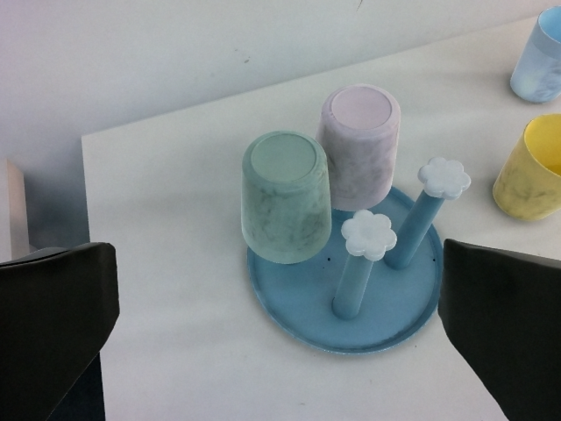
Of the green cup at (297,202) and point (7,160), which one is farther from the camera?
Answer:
point (7,160)
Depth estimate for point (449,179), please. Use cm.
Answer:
23.8 cm
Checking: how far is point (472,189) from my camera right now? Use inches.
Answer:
15.5 in
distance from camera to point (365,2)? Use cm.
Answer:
42.7 cm
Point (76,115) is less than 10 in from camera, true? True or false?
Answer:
false
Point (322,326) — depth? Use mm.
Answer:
325 mm
